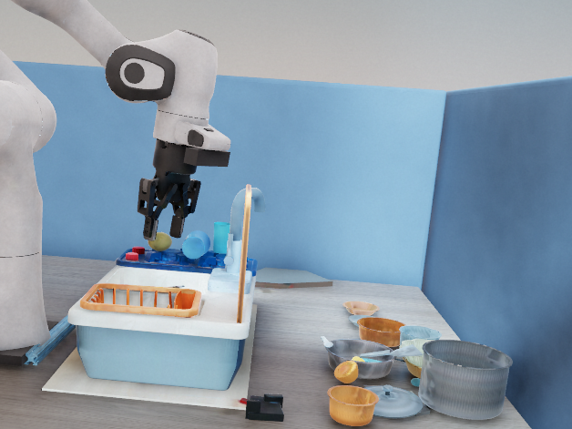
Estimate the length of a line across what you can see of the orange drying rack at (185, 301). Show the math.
Actual span ≈ 15.8 cm
Edges: (85, 294), (200, 304)
Span in the image = √((200 - 85)² + (304 - 294)²) = 115 px
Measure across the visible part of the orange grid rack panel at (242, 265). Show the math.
Actual span ≈ 18.4 cm
Edges: (238, 323), (249, 184)
Span in the image = √((249 - 238)² + (323 - 184)²) = 139 px
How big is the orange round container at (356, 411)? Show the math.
Actual span ≈ 5.7 cm
Edges: (329, 405), (375, 405)
Span in the image = 375 - 329 = 46 px
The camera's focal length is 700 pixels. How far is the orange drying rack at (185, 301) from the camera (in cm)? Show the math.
Depth = focal length · actual span / span in the image = 700 · 15.8 / 115 = 96.2 cm
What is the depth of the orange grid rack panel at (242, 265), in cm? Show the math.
Depth = focal length · actual span / span in the image = 700 · 18.4 / 139 = 92.7 cm
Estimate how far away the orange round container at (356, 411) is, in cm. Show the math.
Depth = focal length · actual span / span in the image = 700 · 5.7 / 46 = 86.7 cm
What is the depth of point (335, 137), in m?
1.640
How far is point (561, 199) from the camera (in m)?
0.924
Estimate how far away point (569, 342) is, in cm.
86.4
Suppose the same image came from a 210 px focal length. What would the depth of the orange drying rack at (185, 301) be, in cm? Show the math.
Depth = focal length · actual span / span in the image = 210 · 15.8 / 115 = 28.9 cm
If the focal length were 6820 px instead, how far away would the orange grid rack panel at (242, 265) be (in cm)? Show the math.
Depth = focal length · actual span / span in the image = 6820 · 18.4 / 139 = 902.8 cm
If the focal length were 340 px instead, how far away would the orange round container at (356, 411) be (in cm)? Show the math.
Depth = focal length · actual span / span in the image = 340 · 5.7 / 46 = 42.1 cm
